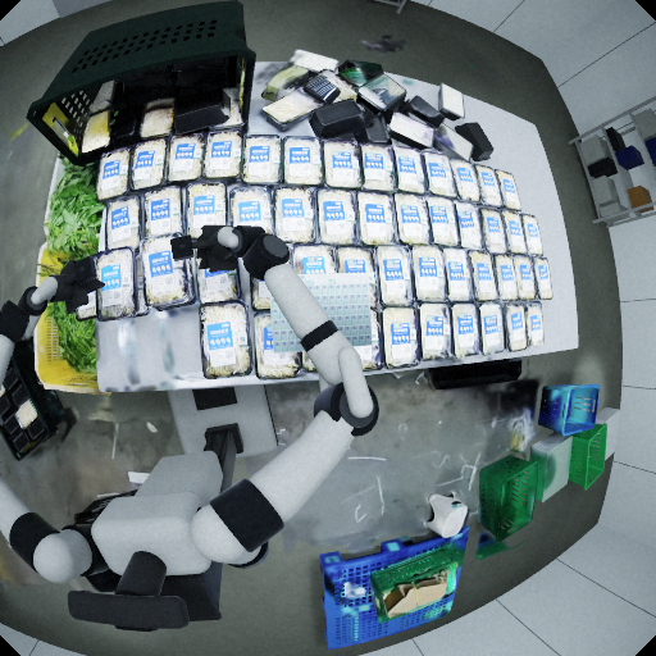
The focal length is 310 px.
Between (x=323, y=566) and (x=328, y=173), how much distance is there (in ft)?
6.698

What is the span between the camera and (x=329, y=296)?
2.718ft

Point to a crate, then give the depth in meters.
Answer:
(217, 28), 0.502 meters

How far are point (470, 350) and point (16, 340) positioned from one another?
1.192 m

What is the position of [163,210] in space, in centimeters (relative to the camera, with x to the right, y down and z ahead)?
(-46.3, -33.0, 74.3)

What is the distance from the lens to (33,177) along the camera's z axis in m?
1.245

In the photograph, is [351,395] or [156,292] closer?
[351,395]

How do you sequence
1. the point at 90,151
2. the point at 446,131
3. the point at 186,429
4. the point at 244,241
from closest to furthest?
1. the point at 244,241
2. the point at 90,151
3. the point at 446,131
4. the point at 186,429

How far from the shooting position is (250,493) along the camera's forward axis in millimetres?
334

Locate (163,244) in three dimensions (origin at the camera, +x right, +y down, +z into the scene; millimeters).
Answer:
(-410, -209, 677)

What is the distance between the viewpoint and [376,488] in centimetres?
173.0

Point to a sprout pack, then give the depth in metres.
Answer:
(108, 264), 0.632 metres

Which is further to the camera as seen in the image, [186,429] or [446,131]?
[186,429]

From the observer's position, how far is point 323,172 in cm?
85.9

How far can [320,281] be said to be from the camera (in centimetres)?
82.3

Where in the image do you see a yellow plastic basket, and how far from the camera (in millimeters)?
(51, 368), 935 millimeters

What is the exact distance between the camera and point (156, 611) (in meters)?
0.208

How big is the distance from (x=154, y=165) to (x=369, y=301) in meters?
0.761

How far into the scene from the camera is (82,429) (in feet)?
4.402

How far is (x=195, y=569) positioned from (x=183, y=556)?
3.1 cm
